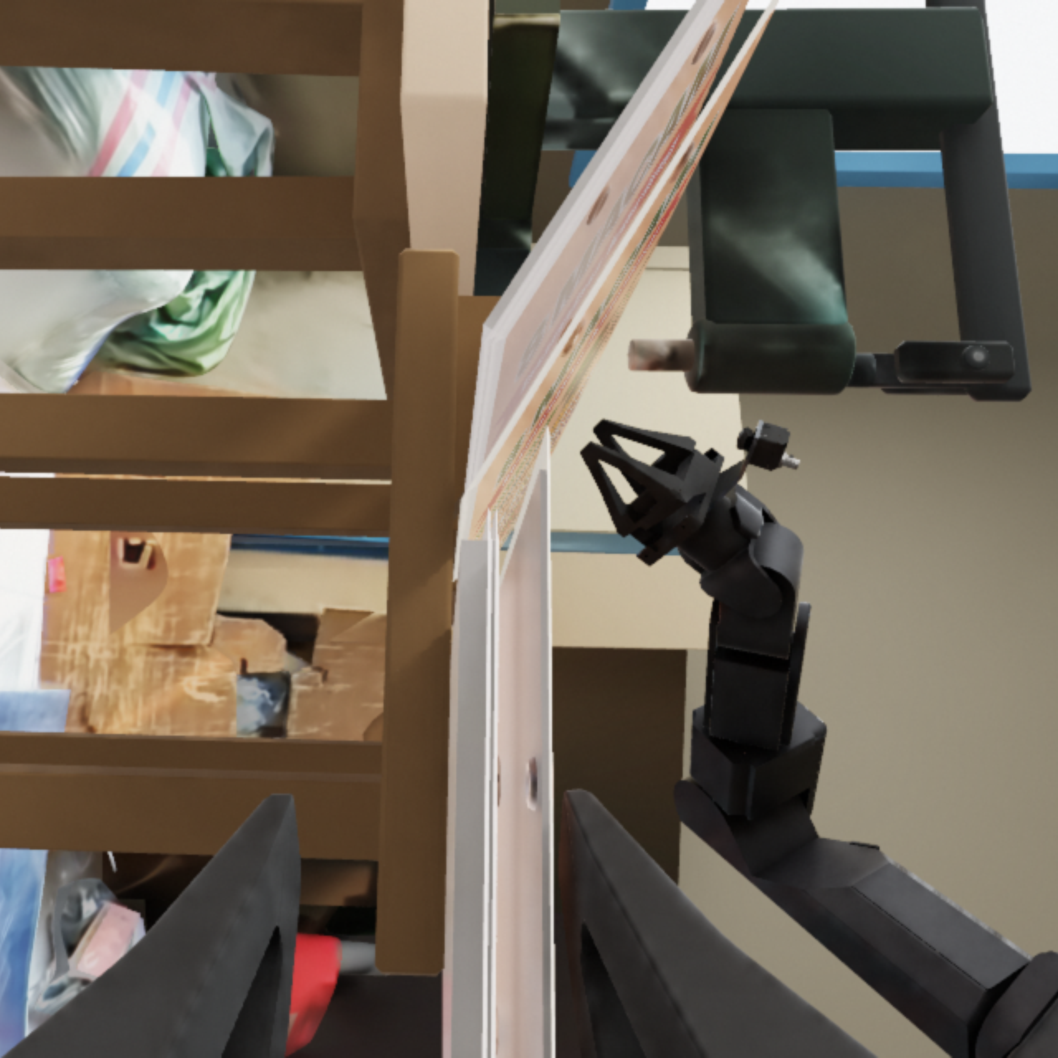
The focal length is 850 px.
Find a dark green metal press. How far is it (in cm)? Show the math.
Position in the image: (794, 298)
Opposite edges: (686, 200), (1010, 200)
Apparent size = 1010 - 686 = 324 px
Actual size: about 17.6 cm
Depth = focal length * actual size / apparent size = 850 * 17.6 / 324 = 46.2 cm
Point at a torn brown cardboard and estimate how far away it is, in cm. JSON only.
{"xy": [338, 667], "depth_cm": 155.5}
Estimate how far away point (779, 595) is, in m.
0.67
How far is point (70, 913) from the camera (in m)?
1.38
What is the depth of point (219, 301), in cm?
146.8
